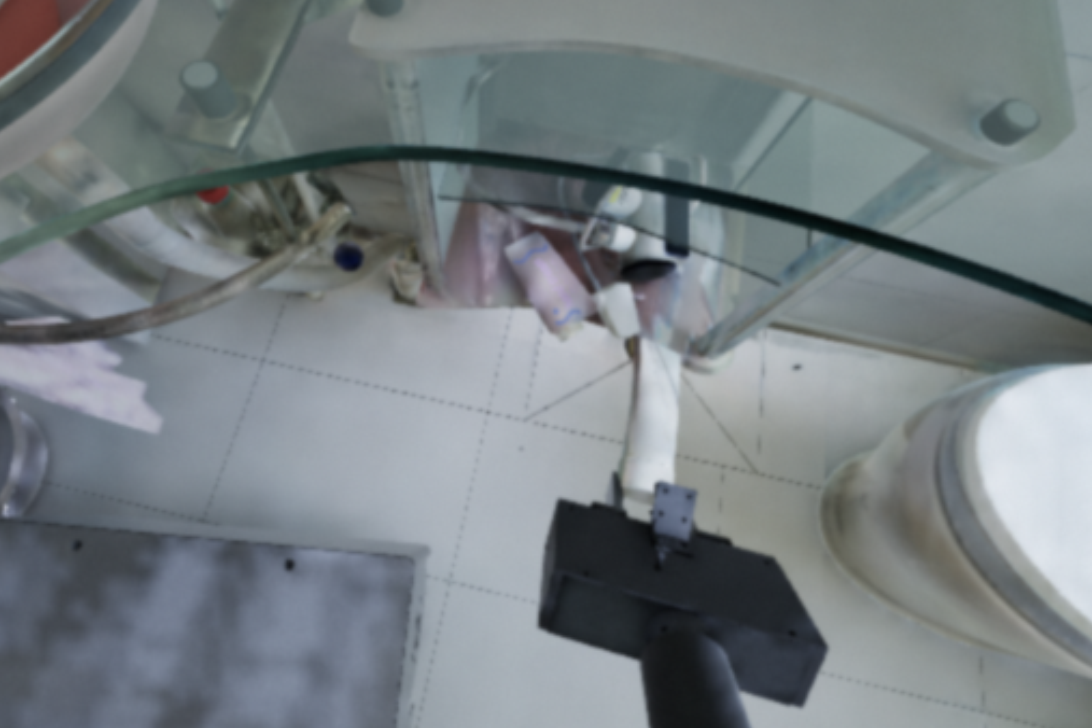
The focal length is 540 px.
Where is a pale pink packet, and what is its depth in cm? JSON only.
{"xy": [561, 283], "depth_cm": 63.7}
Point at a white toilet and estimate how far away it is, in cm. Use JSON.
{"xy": [938, 580], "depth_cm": 65.7}
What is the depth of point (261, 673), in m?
0.59
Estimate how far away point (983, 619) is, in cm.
65.0
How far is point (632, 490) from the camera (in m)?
0.46
